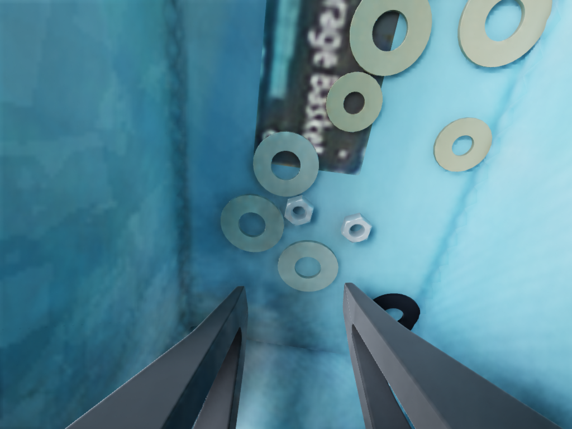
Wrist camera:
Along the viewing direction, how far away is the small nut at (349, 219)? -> 99mm.
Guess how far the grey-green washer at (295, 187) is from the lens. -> 98mm.
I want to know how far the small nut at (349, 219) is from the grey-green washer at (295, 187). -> 23mm.
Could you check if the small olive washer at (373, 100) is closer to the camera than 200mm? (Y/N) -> Y.
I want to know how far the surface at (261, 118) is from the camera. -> 91mm.
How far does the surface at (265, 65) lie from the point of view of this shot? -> 84mm.
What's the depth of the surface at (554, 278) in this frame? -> 64mm.
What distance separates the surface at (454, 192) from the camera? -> 96mm.
